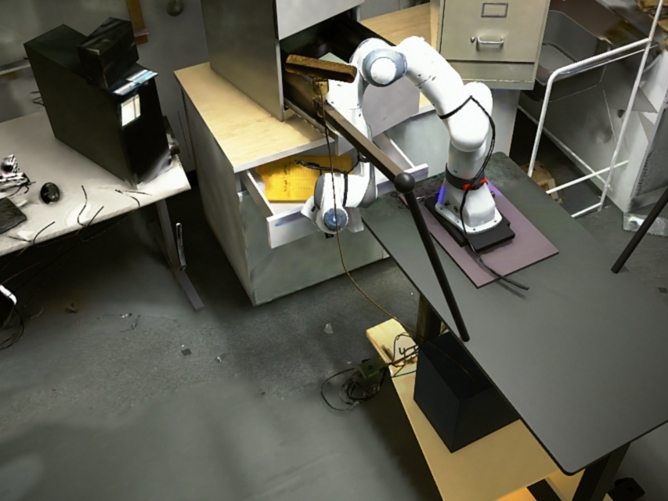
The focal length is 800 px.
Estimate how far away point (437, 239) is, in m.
2.505
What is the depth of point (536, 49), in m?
2.909
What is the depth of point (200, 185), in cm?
349.8
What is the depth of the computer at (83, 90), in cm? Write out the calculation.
True size ≈ 58.5 cm
Edges: (26, 54), (169, 145)
Size in pixels = sqrt((169 - 26)^2 + (145 - 54)^2) = 169 px
Depth = focal length * true size / size in pixels = 800 * 58.5 / 169 = 276.9 cm
